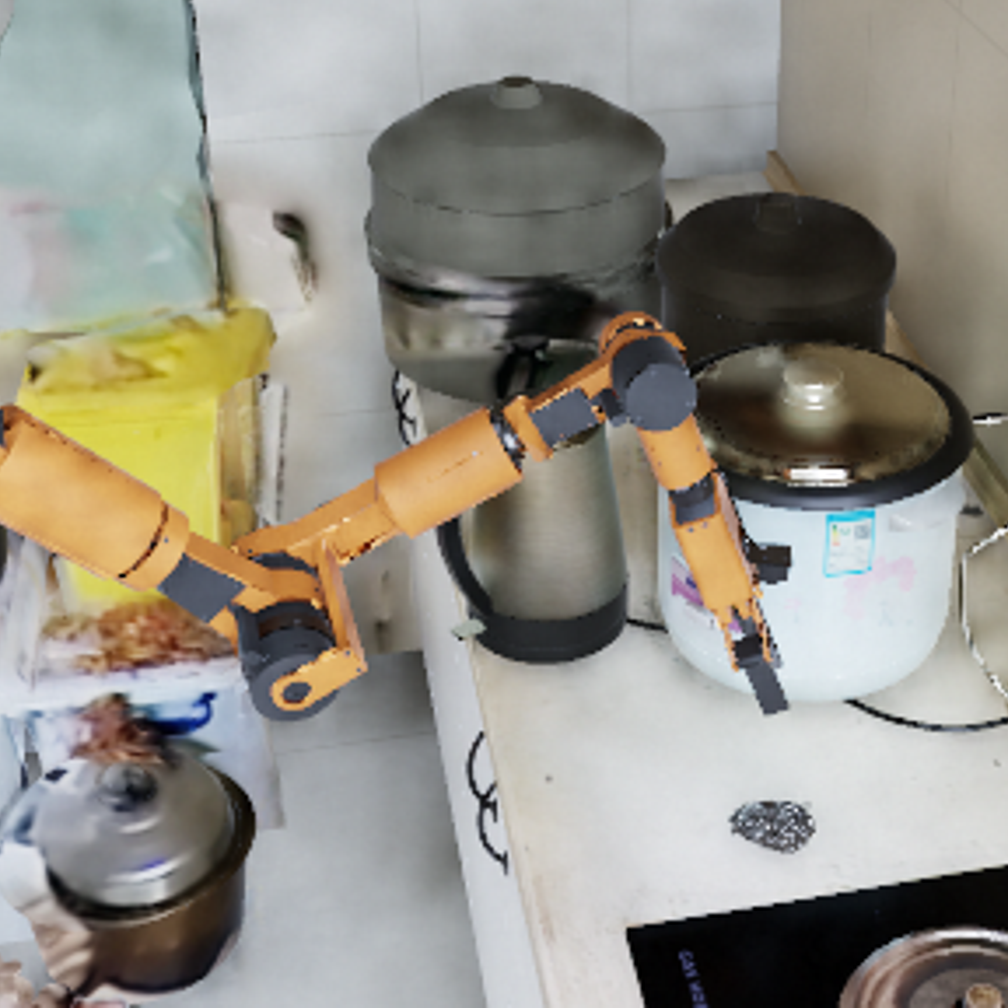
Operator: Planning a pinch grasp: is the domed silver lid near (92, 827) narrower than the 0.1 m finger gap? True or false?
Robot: False
